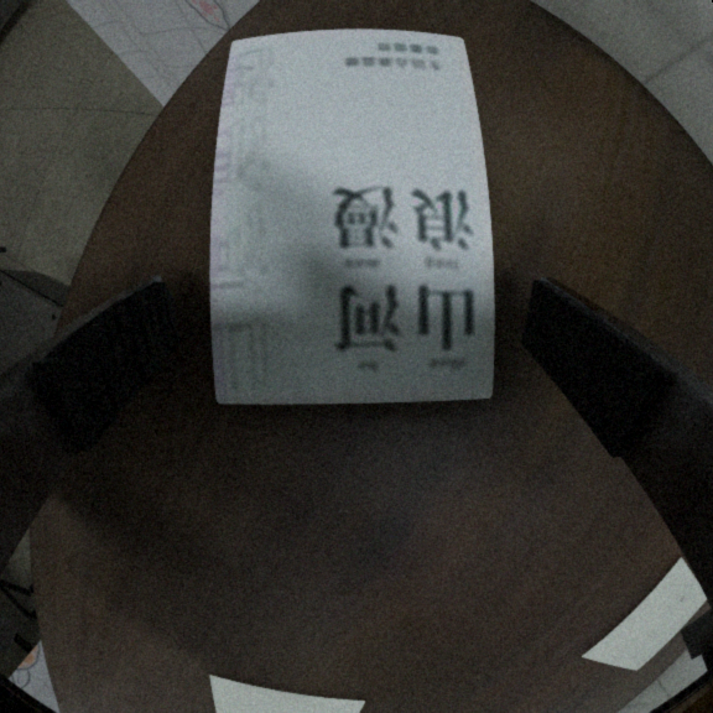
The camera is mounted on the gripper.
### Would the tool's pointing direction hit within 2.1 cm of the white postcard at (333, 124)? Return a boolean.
False

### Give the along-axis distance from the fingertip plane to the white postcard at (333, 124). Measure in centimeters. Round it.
Around 4 cm forward.

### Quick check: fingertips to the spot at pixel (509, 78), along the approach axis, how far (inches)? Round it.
About 2 in along the axis.

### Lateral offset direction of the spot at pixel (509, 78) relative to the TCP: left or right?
Right, as far as I can tell.

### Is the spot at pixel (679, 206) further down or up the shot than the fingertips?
In the shot, the spot at pixel (679, 206) appears further up.

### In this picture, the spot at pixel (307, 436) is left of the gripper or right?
The spot at pixel (307, 436)? left.

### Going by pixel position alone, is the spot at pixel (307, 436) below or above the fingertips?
The spot at pixel (307, 436) appears below the fingertips in the frame.

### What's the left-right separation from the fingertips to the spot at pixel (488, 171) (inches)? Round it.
Roughly 2 in to the right.

